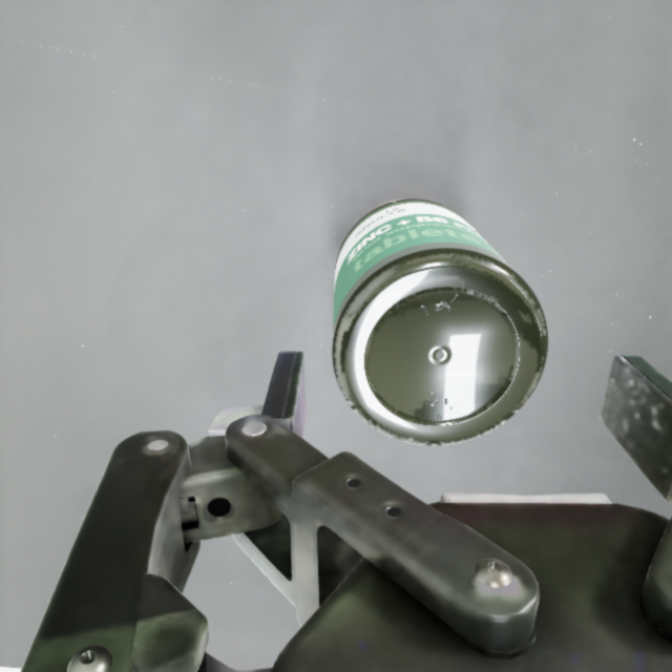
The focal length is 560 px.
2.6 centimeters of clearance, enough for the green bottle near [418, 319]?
no
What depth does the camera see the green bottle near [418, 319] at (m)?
0.160 meters
